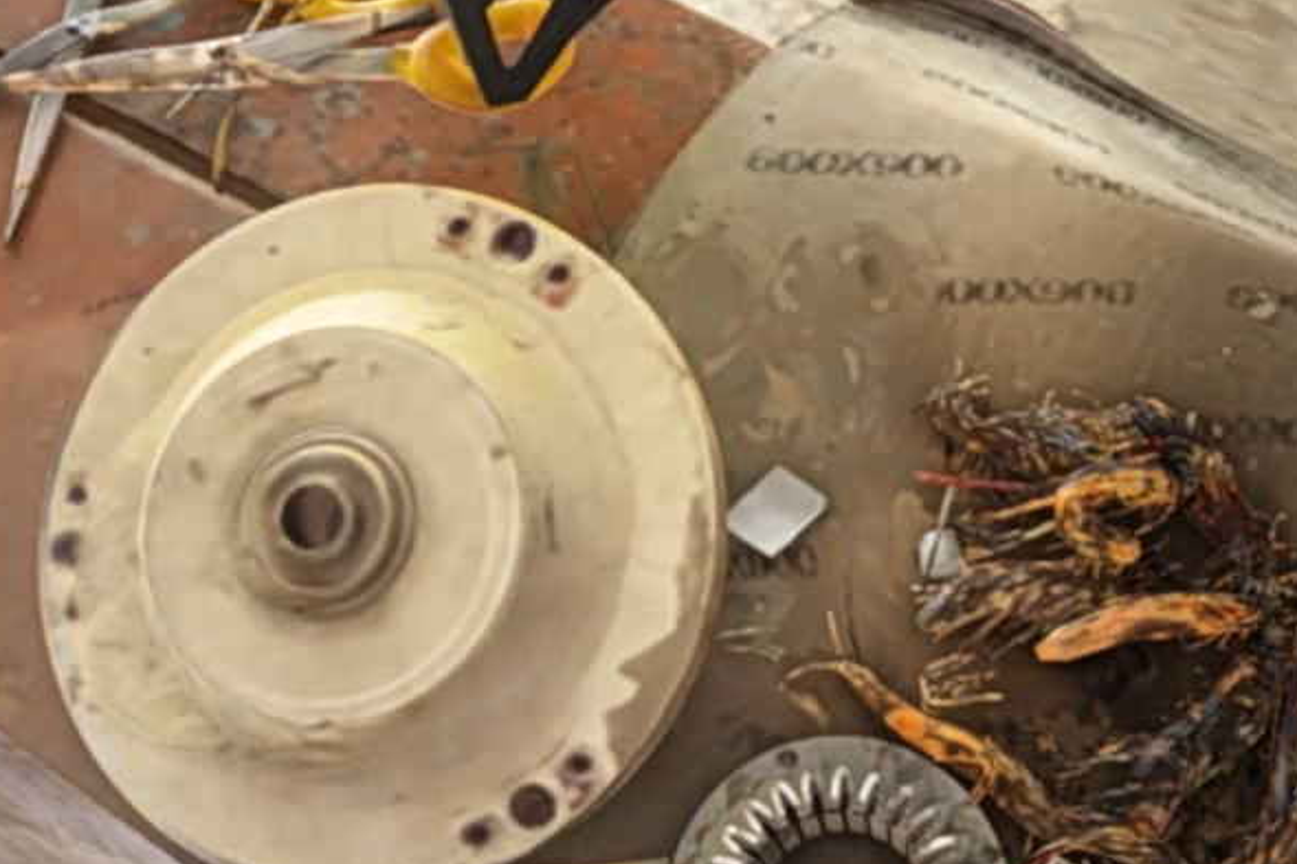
Question: Planning a pinch grasp: is the cream fan motor casing narrower than the 100 mm finger gap? Return JSON.
Answer: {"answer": false}

Question: Please identify which of the yellow handled scissors at (366, 20) and the cream fan motor casing is nearest the camera. Return JSON.
Answer: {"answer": "cream fan motor casing"}

